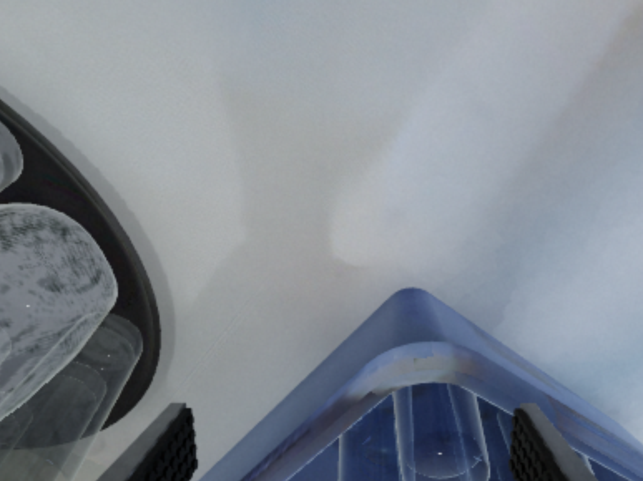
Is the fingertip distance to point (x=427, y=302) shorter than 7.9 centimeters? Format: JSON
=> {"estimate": false}
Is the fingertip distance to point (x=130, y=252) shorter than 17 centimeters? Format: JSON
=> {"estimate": false}
